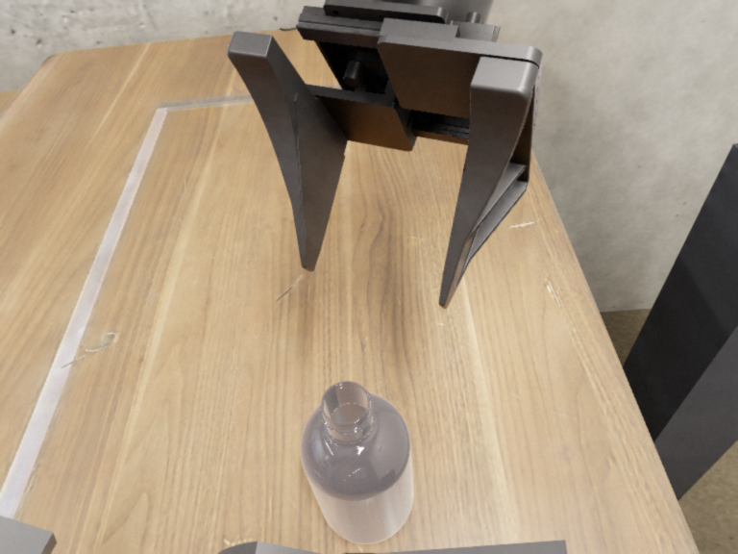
What's the depth of the grey bottle near (372,468) in this frame? Round it.
27 centimetres.

Which is more close to camera, the spot at (615,290) or the spot at (545,440)?
The spot at (545,440).

Judging by depth only, is the spot at (102,194) nearer to the viewer than the spot at (123,495)? True or false?
False.

What's the depth of the spot at (214,18) in this frame? Round it.
90 centimetres.

